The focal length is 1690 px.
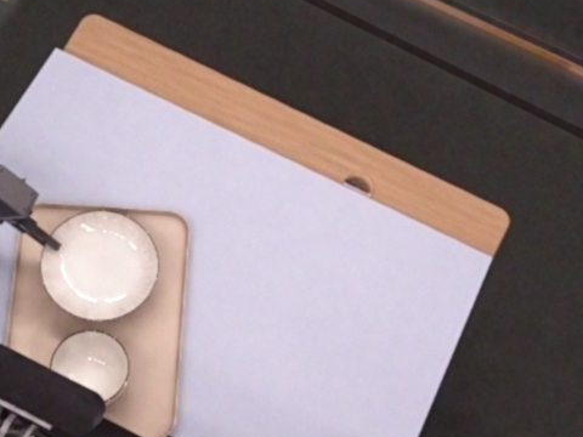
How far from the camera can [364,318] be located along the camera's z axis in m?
2.62

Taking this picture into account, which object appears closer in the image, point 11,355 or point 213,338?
point 11,355

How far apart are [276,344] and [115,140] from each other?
42.9 cm

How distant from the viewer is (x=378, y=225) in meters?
2.68

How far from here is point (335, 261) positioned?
265.2 cm

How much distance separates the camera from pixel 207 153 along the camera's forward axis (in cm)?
271.4

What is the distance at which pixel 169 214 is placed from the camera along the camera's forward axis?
2.66 metres

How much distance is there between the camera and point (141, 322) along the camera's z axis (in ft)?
8.49

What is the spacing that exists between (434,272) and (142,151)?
505mm

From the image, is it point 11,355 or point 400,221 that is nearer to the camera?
point 11,355

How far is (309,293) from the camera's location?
2.63 meters

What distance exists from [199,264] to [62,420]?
0.84 meters

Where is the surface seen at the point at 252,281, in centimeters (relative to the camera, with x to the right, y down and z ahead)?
(-6.2, 9.8, 263.0)

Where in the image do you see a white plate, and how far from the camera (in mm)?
[120, 273], 2586 mm

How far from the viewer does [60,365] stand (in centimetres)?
252.4

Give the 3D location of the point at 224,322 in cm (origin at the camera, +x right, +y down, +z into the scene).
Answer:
(-10.4, 16.0, 259.9)

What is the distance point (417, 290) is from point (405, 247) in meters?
0.08

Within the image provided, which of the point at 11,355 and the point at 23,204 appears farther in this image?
the point at 23,204
